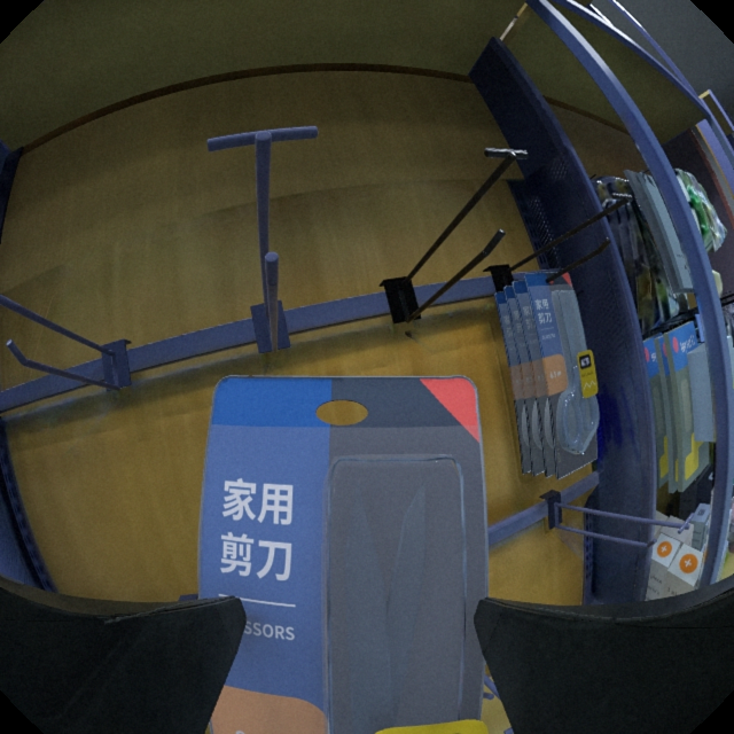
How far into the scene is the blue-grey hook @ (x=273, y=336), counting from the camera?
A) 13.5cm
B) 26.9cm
B)
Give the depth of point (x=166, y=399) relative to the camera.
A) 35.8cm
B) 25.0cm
A)
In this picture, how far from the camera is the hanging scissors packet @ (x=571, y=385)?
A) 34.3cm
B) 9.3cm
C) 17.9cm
A)
